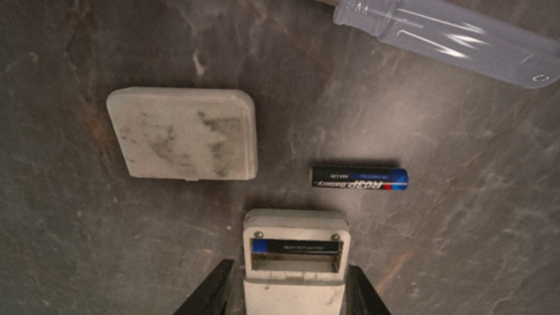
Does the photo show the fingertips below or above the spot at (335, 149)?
Below

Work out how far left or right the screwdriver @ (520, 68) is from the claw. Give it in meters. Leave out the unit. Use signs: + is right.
+0.074

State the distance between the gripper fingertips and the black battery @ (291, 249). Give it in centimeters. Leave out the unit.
1.3

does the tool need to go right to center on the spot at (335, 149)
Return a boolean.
True

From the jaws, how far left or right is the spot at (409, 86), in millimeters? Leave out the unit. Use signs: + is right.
+46

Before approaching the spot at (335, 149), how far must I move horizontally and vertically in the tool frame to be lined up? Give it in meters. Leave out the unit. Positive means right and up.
[+0.019, +0.047]

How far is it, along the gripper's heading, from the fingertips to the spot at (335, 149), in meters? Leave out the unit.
0.029

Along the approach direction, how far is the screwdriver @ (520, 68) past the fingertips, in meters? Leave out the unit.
0.017

